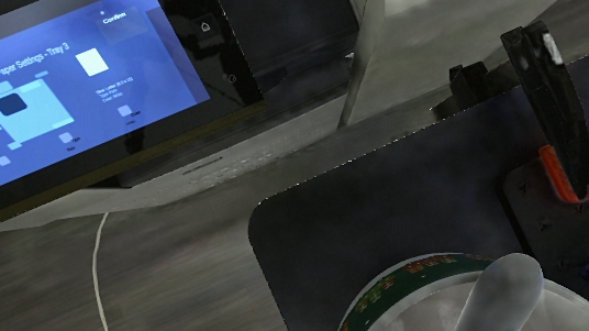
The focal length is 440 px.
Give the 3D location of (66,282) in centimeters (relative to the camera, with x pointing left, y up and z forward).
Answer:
(68.3, -35.6, 142.7)

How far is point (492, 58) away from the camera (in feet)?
4.469

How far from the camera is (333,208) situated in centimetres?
27.1

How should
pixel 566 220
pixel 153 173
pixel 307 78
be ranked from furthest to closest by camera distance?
1. pixel 153 173
2. pixel 307 78
3. pixel 566 220

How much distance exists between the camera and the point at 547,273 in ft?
0.814

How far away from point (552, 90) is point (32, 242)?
5.109 ft

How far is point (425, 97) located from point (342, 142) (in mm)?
304

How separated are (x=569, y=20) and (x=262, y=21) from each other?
1259 mm

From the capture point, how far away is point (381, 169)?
27.0 cm

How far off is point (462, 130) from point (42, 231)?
1476 mm

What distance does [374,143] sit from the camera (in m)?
1.377

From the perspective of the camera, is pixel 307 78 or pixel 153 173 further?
pixel 153 173

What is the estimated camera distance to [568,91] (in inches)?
8.65

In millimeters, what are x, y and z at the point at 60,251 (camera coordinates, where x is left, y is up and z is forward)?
(702, -263, 1434)

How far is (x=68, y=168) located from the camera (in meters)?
0.436

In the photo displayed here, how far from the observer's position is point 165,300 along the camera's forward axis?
139.9 cm

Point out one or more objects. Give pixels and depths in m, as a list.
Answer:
- marker (519,277): 0.126 m

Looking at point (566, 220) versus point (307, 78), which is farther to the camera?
point (307, 78)
